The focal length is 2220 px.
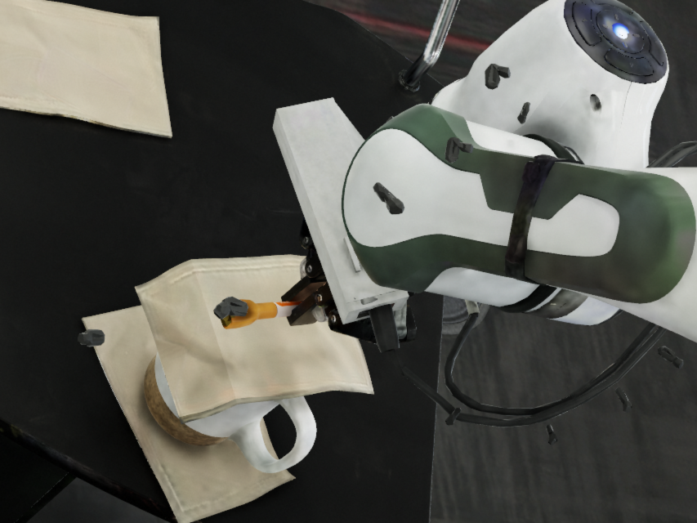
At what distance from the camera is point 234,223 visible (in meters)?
1.701

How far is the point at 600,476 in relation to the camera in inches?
126.73

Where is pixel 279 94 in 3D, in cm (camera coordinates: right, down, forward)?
(-5.6, -13.5, 179.3)

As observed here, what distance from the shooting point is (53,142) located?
1644 millimetres

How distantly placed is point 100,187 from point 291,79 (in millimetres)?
232

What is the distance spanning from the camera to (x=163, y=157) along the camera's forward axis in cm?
169.5

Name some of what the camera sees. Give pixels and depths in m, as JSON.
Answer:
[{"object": "beige rectangle", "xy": [38, 47], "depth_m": 1.677}]

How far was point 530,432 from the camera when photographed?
3.183 metres

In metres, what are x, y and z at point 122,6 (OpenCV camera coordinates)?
(-0.178, -0.201, 1.747)

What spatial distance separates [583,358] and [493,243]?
223.8 cm

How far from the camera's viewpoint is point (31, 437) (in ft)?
4.958

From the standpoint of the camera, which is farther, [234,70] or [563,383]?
[563,383]

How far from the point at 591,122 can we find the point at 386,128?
0.377 feet

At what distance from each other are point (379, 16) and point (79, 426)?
1969 mm

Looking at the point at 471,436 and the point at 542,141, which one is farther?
the point at 471,436

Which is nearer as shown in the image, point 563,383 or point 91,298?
point 91,298

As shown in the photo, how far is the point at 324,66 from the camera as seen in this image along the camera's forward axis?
183.7cm

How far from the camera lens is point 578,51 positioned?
1.203 meters
